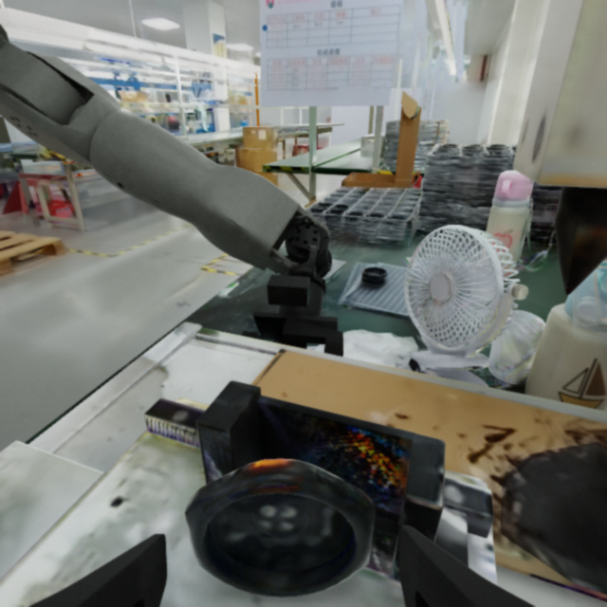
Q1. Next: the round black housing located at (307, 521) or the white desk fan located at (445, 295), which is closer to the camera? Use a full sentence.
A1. Weighing the round black housing located at (307, 521) against the white desk fan located at (445, 295) for camera distance, the nearer is the round black housing.

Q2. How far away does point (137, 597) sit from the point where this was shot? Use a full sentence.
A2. In camera coordinates, point (137, 597) has a depth of 86 millimeters.

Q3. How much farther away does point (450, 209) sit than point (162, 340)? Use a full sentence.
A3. In this image, point (450, 209) is behind point (162, 340) by roughly 721 millimeters.

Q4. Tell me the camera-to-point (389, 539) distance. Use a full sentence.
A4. The estimated depth of point (389, 539) from the camera is 117 millimeters.

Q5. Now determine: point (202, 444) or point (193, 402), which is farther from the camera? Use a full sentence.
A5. Of point (202, 444) and point (193, 402), the camera is farther from point (193, 402).

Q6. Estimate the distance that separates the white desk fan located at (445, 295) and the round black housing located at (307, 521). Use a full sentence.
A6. The real-world distance between the white desk fan located at (445, 295) and the round black housing located at (307, 521) is approximately 392 millimeters.

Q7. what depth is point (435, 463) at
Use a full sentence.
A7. Point (435, 463) is at a depth of 117 millimeters.

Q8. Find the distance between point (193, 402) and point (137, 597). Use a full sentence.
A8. From point (193, 402) to point (137, 597) it is 116 millimeters.

